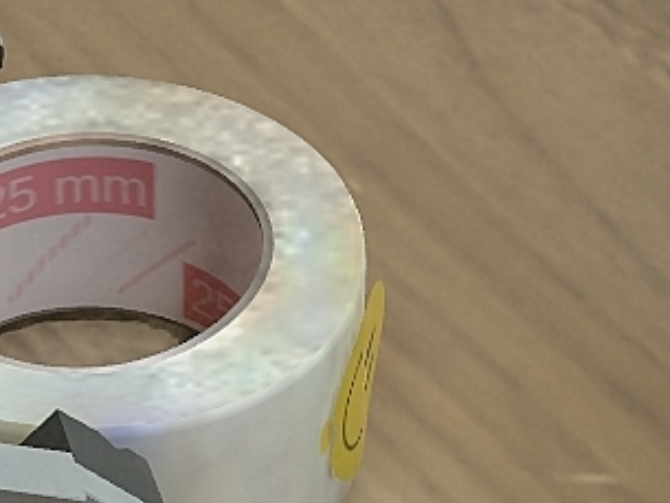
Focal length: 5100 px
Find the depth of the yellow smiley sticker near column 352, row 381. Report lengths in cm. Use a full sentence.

The picture puts the yellow smiley sticker near column 352, row 381 at a depth of 59.7cm.

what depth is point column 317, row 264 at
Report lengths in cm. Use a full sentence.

From where the picture was taken, point column 317, row 264 is about 59.8cm away.

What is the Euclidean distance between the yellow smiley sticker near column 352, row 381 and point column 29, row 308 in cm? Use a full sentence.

The real-world distance between the yellow smiley sticker near column 352, row 381 and point column 29, row 308 is approximately 5.3cm.

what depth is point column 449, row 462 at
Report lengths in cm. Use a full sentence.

The distance between the lens and point column 449, row 462 is 61.5cm.

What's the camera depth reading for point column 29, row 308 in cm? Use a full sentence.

The camera is separated from point column 29, row 308 by 63.1cm.

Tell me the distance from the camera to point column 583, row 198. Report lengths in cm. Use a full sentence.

The z-distance from the camera to point column 583, row 198 is 65.4cm.

